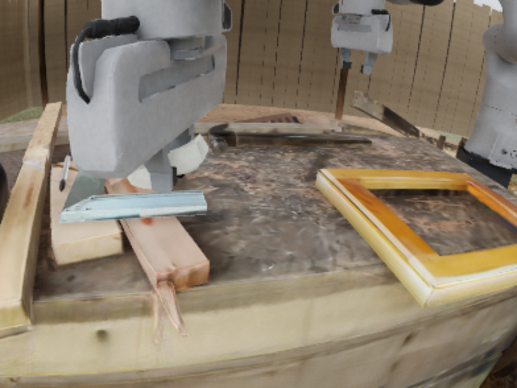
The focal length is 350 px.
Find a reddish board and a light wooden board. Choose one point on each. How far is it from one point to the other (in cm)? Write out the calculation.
Reddish board: at (182, 256), depth ~ 29.6 cm
Light wooden board: at (67, 236), depth ~ 29.7 cm
Gap across the image ~ 11.4 cm
Depth gap = 29.7 - 29.6 = 0.1 cm
Distance = sqrt(gap across the image**2 + depth gap**2) = sqrt(11.4**2 + 0.1**2) = 11.4 cm
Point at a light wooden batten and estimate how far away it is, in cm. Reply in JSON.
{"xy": [21, 238], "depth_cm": 28.4}
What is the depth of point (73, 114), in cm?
16.8
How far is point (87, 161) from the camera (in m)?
0.180
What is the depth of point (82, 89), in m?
0.154
